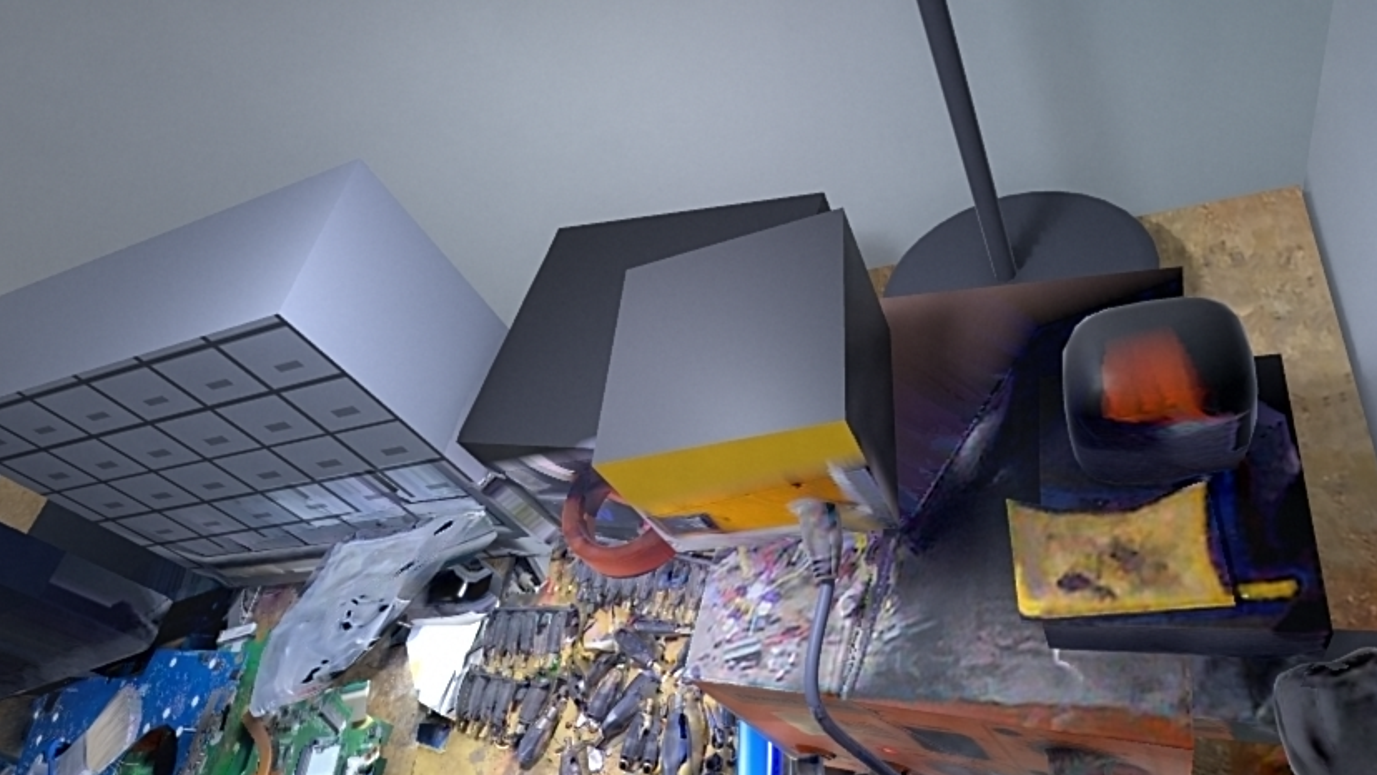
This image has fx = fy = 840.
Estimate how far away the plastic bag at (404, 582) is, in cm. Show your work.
Physical size: about 17.0 cm
Edges: (266, 643), (483, 548)
Size in pixels = sqrt((483 - 266)^2 + (643 - 548)^2) = 237 px
Distance from the camera = focal length * physical size / size in pixels = 840 * 17.0 / 237 = 60.3 cm
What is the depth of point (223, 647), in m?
0.650
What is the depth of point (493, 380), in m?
0.521
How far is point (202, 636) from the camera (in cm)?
71.2
